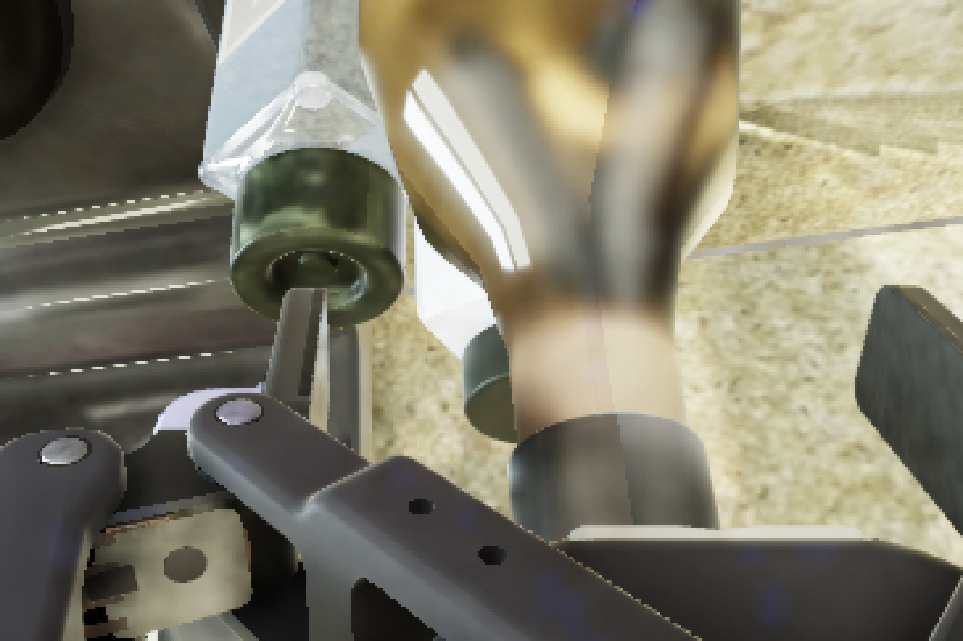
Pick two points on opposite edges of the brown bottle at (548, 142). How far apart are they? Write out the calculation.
Real size ≈ 6.3 cm
Edges: (388, 142), (738, 142)
Apparent size = 738 − 388 = 350 px
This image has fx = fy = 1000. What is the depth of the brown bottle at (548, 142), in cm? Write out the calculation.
Distance = focal length × real size ÷ apparent size = 1000 × 6.3 ÷ 350 = 18.0 cm
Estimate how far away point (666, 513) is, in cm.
13.8
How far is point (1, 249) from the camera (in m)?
0.505
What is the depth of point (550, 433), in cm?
14.9
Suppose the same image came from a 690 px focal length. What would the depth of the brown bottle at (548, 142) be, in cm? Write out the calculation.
Distance = focal length × real size ÷ apparent size = 690 × 6.3 ÷ 350 = 12.4 cm
